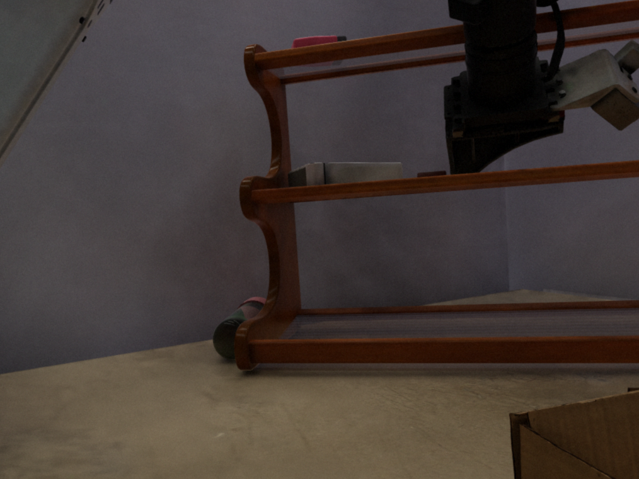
**Looking at this photo, what's the depth of the surface at <377, 310>?
(A) 29.5 centimetres (B) 6.1 centimetres (C) 13.4 centimetres (D) 64.8 centimetres**
(D)

**Looking at this photo, what's the depth of the brown wooden rack located at <373, 337>?
(A) 34.9 centimetres (B) 92.3 centimetres (C) 56.8 centimetres (D) 21.5 centimetres**
(C)

**Looking at this photo, what's the depth of the surface at <17, 307>?
(A) 29.4 centimetres (B) 60.8 centimetres**
(B)

**Looking at this photo, what's the depth of the surface at <193, 111>?
(A) 232.4 centimetres (B) 70.3 centimetres (C) 156.0 centimetres (D) 104.7 centimetres**
(B)

**Looking at this photo, what's the depth of the surface at <516, 3>?
(A) 93.6 centimetres (B) 20.6 centimetres (C) 43.9 centimetres (D) 9.7 centimetres**
(C)

**Looking at this photo, what's the depth of the surface at <67, 478>?
(A) 65.2 centimetres (B) 131.6 centimetres (C) 32.3 centimetres**
(C)

**Roughly how far is the surface at <67, 478> from the brown wooden rack located at <373, 337> in the actual scene?
(A) 31.6 centimetres (B) 55.7 centimetres**
(A)

